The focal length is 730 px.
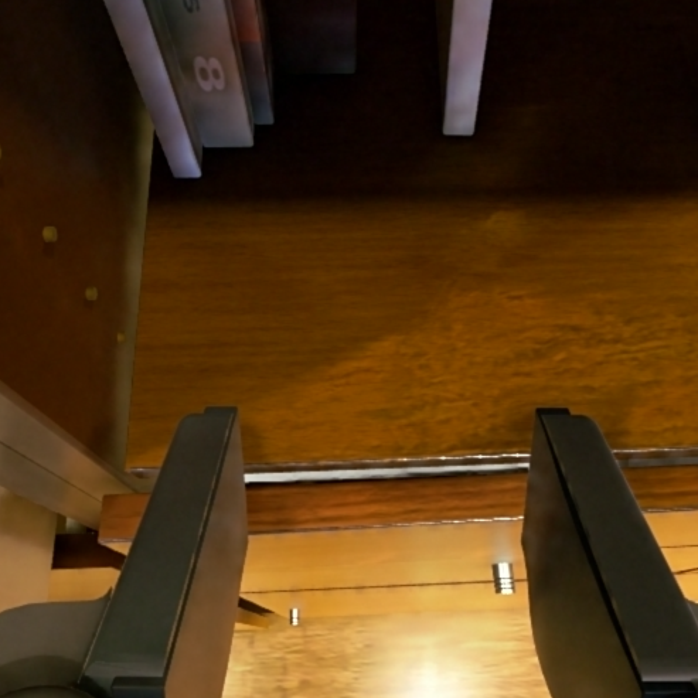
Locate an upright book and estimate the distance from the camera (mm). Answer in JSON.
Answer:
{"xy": [174, 126], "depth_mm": 248}

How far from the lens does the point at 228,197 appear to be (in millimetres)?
275

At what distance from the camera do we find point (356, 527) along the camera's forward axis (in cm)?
24.7

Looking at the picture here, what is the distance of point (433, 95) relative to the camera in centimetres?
29.5

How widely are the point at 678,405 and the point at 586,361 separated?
33mm

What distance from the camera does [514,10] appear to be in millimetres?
313

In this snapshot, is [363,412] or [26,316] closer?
[26,316]

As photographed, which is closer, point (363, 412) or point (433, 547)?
point (363, 412)

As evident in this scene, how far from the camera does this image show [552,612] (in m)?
0.073

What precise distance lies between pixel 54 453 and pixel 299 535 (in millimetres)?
86

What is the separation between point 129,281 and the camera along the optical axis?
0.267m

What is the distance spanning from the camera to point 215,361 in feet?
0.825

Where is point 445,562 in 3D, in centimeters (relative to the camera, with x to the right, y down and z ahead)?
(5.1, 11.2, 39.0)

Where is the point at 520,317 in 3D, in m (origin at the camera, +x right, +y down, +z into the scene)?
(0.061, -0.011, 0.260)

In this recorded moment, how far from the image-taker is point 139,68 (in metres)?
0.221

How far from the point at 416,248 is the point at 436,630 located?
3.626ft

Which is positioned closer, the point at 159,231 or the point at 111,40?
the point at 111,40

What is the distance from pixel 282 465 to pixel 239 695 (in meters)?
1.106
